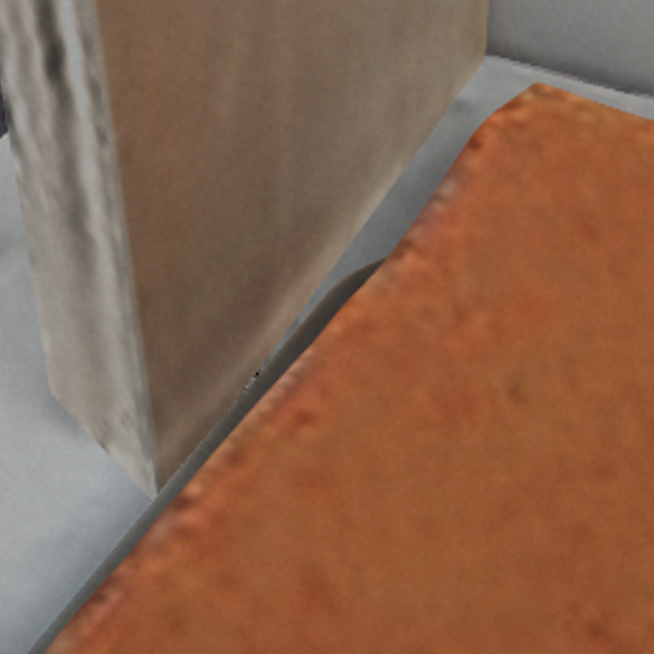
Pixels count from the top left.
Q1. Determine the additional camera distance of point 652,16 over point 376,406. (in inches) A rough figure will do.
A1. 2 inches farther.

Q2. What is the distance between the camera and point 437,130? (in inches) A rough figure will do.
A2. 8 inches from the camera.

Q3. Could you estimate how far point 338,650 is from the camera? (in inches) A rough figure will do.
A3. Its depth is about 5 inches.

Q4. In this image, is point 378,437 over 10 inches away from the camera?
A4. no

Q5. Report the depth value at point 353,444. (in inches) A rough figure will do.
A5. Approximately 6 inches.

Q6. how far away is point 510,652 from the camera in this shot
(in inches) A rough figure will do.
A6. 5 inches from the camera.

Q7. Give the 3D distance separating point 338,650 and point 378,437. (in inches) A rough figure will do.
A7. approx 1 inch

